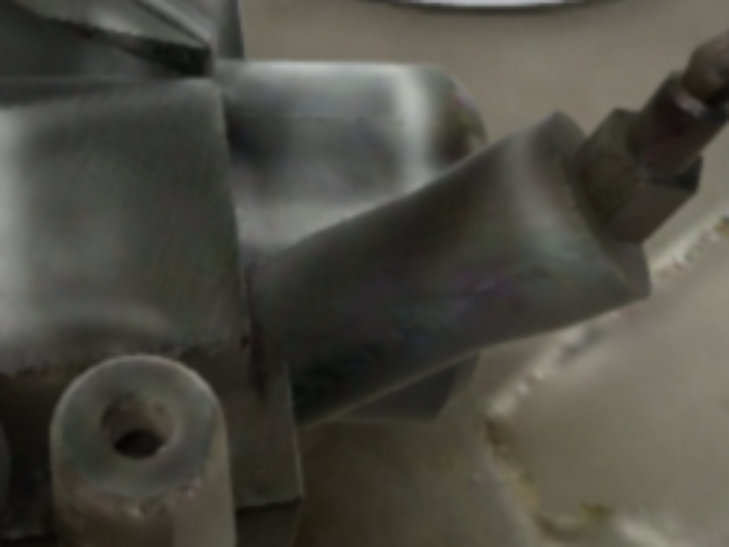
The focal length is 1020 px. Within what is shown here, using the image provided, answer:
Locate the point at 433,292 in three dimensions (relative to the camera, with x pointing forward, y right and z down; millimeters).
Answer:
(108, 7, 2)

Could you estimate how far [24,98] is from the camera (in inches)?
3.90

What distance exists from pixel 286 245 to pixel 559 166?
0.03 meters

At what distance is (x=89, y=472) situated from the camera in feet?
0.27

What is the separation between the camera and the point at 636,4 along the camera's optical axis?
225mm

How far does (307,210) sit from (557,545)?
0.07 m

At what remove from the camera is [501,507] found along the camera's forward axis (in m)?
0.15

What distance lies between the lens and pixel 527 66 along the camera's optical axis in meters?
0.21

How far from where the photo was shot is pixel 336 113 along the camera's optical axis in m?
0.13

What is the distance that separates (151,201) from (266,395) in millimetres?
25

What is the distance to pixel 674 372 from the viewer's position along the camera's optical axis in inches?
6.80

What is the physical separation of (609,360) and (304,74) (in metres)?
0.07

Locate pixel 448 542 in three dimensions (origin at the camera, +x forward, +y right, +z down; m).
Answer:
(0.149, 0.011, 0.038)

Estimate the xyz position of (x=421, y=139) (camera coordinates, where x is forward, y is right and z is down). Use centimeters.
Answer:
(12.5, 0.6, -1.6)

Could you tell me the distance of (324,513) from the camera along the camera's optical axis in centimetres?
14.9

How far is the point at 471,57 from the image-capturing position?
210 mm
